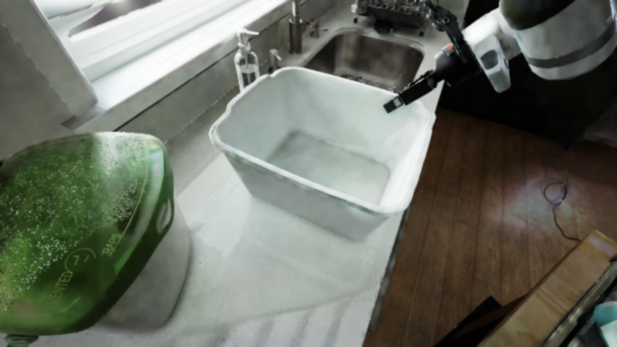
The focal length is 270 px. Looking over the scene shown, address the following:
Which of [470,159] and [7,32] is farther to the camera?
[470,159]

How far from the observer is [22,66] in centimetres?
42.7

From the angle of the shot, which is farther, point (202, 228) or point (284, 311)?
point (202, 228)

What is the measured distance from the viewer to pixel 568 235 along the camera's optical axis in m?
1.592

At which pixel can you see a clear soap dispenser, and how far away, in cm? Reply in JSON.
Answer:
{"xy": [244, 56], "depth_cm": 76.6}

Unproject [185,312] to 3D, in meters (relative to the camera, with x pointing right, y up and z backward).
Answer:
(-0.209, -0.236, -0.455)

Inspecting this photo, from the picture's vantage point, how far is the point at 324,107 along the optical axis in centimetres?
66.8

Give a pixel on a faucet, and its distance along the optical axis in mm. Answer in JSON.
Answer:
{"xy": [296, 31], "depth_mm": 981}

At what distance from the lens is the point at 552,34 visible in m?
0.338

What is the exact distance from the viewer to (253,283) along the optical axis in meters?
0.489

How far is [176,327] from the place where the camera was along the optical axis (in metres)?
0.440

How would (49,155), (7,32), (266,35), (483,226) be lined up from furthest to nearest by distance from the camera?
(483,226), (266,35), (7,32), (49,155)

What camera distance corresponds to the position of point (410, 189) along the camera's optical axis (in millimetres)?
409

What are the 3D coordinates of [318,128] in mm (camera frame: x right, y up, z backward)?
(27, 119, -714)

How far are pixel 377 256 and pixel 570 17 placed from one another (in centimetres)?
44.1

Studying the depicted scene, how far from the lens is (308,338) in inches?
17.12

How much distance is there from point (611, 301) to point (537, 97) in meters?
1.818

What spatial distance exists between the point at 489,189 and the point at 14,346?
214.9cm

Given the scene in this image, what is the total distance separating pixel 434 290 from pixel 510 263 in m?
0.487

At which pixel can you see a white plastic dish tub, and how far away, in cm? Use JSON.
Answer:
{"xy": [361, 158], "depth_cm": 69.3}
